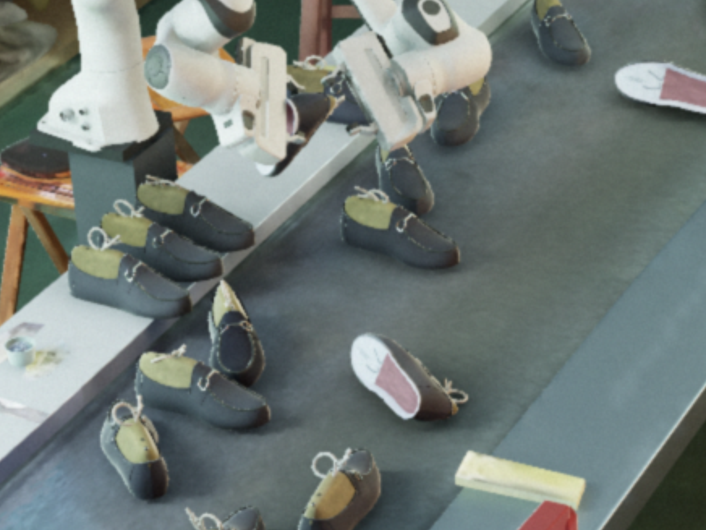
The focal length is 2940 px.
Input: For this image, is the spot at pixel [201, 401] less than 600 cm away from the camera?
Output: Yes.
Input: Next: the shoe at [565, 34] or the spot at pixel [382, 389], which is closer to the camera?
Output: The spot at pixel [382, 389].
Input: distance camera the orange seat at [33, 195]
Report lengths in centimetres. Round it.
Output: About 571 cm.
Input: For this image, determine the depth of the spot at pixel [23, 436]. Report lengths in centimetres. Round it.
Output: About 448 cm.
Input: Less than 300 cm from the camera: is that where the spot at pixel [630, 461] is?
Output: No.
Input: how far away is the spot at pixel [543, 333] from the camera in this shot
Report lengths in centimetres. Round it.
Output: About 474 cm.
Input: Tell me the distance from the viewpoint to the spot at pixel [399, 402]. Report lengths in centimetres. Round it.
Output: About 452 cm.
